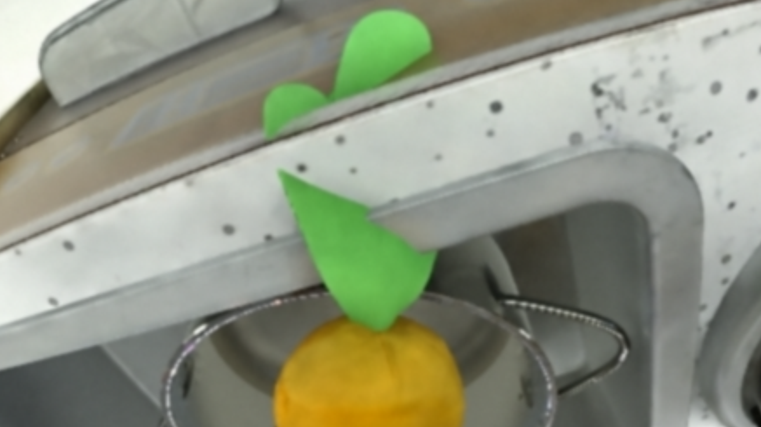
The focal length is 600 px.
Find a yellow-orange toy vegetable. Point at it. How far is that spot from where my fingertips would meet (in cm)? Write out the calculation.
Where the fingertips would meet: at (364, 425), depth: about 15.6 cm
Yellow-orange toy vegetable: at (370, 408), depth: about 11.9 cm
Forward = object depth - fingertip depth = 11.9 - 15.6 = -3.7 cm
Right of the fingertips: about 0.0 cm
Down from the fingertips: about -1.6 cm
Total distance = sqrt(forward^2 + right^2 + down^2) = sqrt((-3.7)^2 + 0.0^2 + (-1.6)^2) = 4.0 cm
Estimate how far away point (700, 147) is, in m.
0.116
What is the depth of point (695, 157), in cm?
11.8
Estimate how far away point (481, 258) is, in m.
0.178
